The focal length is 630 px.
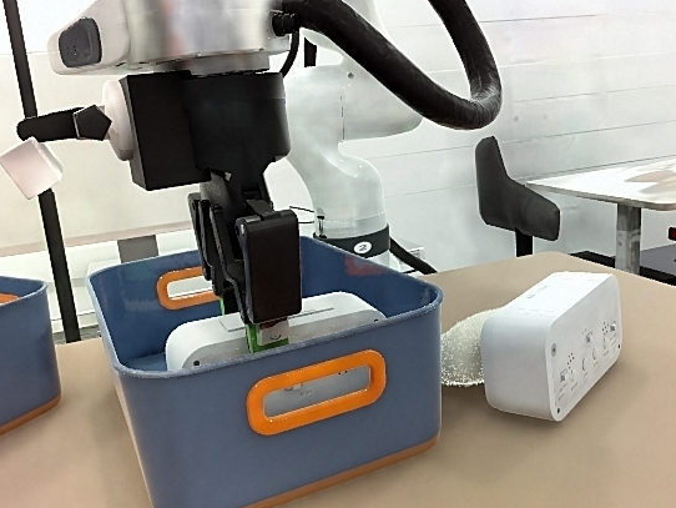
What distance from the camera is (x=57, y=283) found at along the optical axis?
0.979 m

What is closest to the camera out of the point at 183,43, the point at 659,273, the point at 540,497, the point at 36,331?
the point at 183,43

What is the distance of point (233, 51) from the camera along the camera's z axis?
1.027ft

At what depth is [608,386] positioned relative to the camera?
0.454 m

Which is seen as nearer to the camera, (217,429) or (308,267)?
(217,429)

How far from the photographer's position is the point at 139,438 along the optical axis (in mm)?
332

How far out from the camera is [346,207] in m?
0.922

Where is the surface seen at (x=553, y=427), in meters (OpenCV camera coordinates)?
(0.139, 0.112, 0.407)

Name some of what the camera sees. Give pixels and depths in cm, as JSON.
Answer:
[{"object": "blue basket", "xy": [215, 474], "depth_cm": 33.0}, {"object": "white rounded clock", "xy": [528, 370], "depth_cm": 39.8}]

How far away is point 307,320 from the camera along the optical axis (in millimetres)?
380

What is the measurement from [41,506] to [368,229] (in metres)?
0.631

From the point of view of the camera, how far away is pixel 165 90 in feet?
1.039

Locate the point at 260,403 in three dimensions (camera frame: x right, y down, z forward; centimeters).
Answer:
(-4.1, 7.8, 32.8)

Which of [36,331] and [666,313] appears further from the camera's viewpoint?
[666,313]

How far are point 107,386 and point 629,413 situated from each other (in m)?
0.409

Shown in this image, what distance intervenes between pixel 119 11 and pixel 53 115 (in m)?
0.061

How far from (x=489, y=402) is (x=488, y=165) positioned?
1742mm

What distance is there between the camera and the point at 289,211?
314 mm
